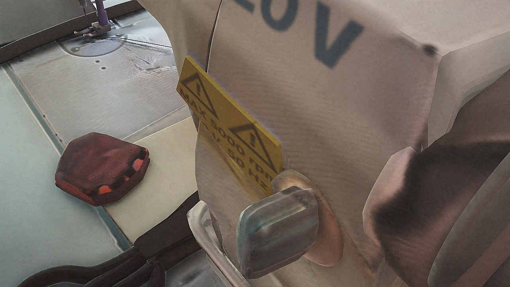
The width of the sewing machine dial at (268, 248) is four centimetres.
The range from the camera to the flat strip at (73, 26) is fifty centimetres.
Of the dark red block at (86, 163) and the sewing machine dial at (268, 248), the more distant from the viewpoint is the dark red block.
The estimated width of the dark red block at (86, 163) is six centimetres.
